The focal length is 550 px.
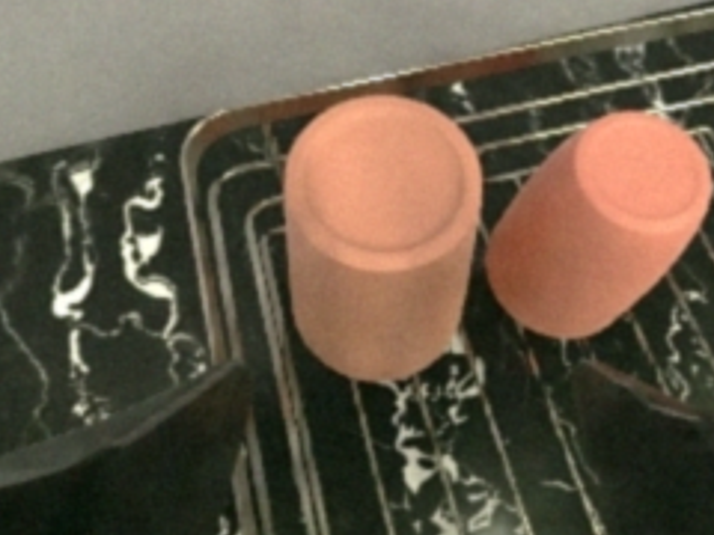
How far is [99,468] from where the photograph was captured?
0.09m

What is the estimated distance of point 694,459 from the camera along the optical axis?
83mm

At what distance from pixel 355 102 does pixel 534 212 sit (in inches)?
3.57

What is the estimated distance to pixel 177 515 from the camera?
10.8 cm

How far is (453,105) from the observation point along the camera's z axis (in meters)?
0.36

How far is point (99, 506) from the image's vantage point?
8.3 cm

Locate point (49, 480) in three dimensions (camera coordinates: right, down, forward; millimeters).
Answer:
(-37, 26, 76)

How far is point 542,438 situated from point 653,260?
0.13 m

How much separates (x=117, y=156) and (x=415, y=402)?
0.768 feet

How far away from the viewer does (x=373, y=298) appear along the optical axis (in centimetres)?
17.5

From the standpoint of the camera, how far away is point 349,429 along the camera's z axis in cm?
29.5

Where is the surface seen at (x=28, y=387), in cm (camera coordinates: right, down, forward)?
(-16.2, 6.0, 31.3)

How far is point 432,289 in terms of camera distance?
178 mm
